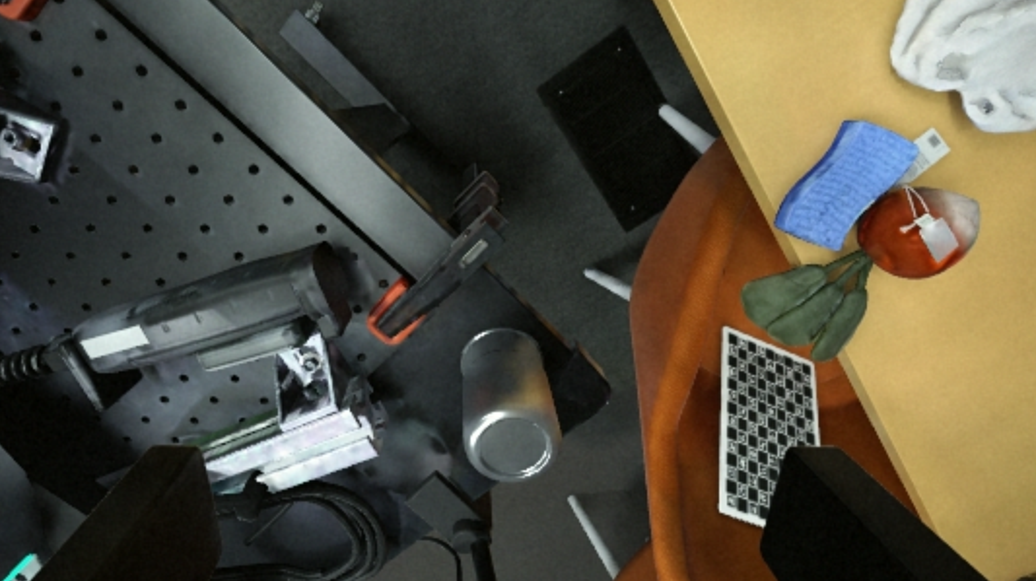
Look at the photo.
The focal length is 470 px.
Measure the width of the metal cylinder at (525, 447) from the image. roughly 5.1 cm
For the log: distance between the blue sponge at (836, 197) and the metal cylinder at (525, 447)? roughly 39.4 cm
The blue sponge at (836, 197): how wide? roughly 6.2 cm
Which is farther away in this picture, the metal cylinder at (525, 447) or the blue sponge at (836, 197)? the blue sponge
